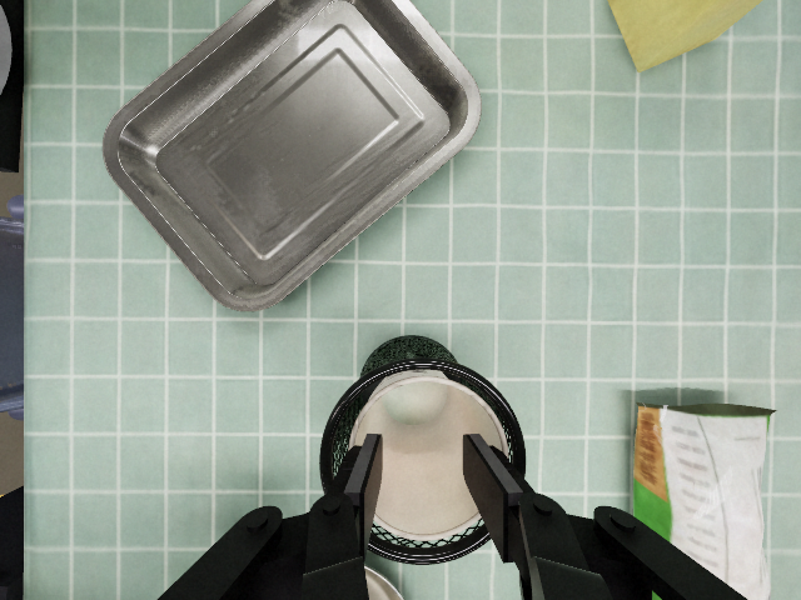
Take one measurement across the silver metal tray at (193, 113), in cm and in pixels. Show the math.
Real size ≈ 25.7 cm
Opposite edges: (161, 237), (424, 17)
Apparent size = √((424 - 161)² + (237 - 17)²) = 343 px
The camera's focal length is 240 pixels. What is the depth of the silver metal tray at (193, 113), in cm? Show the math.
Depth = focal length × real size / apparent size = 240 × 25.7 / 343 = 18.0 cm
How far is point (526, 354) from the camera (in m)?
0.203
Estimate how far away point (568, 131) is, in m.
0.203
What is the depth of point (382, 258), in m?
0.203
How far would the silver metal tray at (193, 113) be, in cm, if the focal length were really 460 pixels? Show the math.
Depth = focal length × real size / apparent size = 460 × 25.7 / 343 = 34.5 cm
